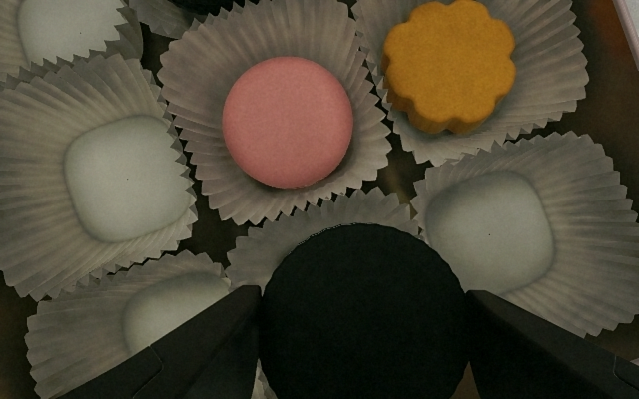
**what's the side-to-side gap from the fingers to the pink round cookie near (291,128)**
left by 17 mm

**what's the side-to-side gap from the fingers to the paper cup near (89,229)**
left by 88 mm

**what's the side-to-side gap from the fingers to the orange scalloped cookie near (448,50)**
right by 32 mm

**Give me the depth of the pink round cookie near (291,128).**
151 mm

**In the wrist camera, up or down from the end effector centerline, how far is the orange scalloped cookie near (448,50)?**
up by 54 mm

**My camera shows the pink round cookie near (291,128); should I move up or down in this frame to point straight at it?**
up

